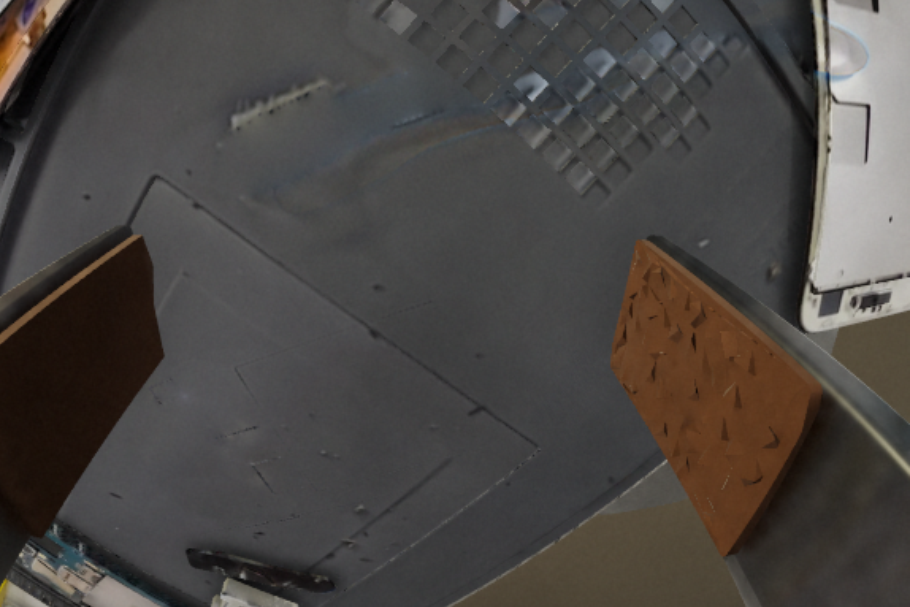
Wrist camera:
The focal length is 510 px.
Say whether point [715, 80] is left of the gripper. Format: JSON
Answer: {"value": false}
Do you need to move left to be aligned with point [785, 137]? Format: JSON
Answer: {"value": false}
quick check: point [271, 300] left or right of the tool tip
Format: JSON
Answer: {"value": "left"}
My hand camera: how far up or down to point [271, 300] from my aim? In centimetres, please. Format: JSON Count up as positive.
Answer: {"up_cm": -2.0}
